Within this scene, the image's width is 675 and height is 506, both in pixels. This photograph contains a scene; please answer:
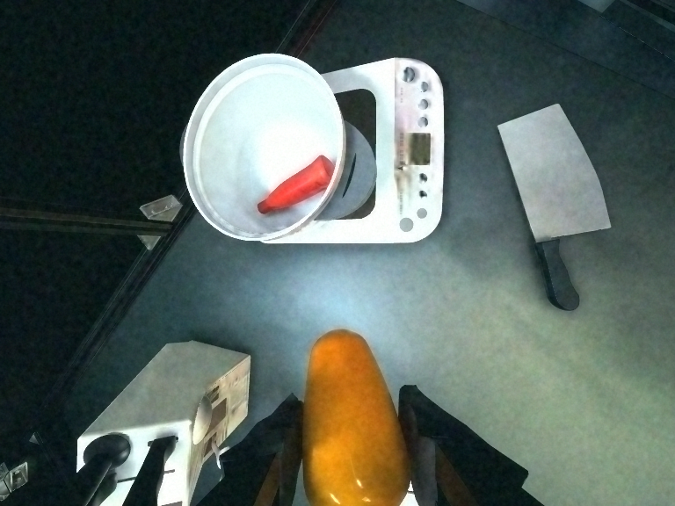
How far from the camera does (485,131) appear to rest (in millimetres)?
199

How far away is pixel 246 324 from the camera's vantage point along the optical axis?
0.273 metres

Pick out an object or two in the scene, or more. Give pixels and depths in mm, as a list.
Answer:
- toy spoon [202,427]: 173 mm
- cleaver [562,158]: 182 mm
- knife [148,496]: 122 mm

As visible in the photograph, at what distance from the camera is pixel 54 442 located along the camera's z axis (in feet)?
1.205

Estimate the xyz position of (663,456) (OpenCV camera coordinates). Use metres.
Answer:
(0.246, 0.154, 0.171)

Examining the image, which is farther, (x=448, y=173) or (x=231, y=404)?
(x=231, y=404)

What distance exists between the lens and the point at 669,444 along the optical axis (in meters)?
0.170

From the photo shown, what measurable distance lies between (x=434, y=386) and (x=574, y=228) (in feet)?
0.582

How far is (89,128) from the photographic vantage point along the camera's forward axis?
7.16 inches

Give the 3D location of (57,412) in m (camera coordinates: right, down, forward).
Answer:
(-0.464, 0.265, 0.376)

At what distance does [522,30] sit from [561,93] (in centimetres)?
6.4

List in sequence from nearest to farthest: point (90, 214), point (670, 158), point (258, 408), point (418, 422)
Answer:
point (418, 422), point (670, 158), point (90, 214), point (258, 408)

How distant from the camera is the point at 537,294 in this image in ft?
0.628

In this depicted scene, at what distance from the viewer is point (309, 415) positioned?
0.231 feet

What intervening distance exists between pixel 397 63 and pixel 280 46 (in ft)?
0.426

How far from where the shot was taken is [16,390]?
314 mm

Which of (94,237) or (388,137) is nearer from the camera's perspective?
(388,137)
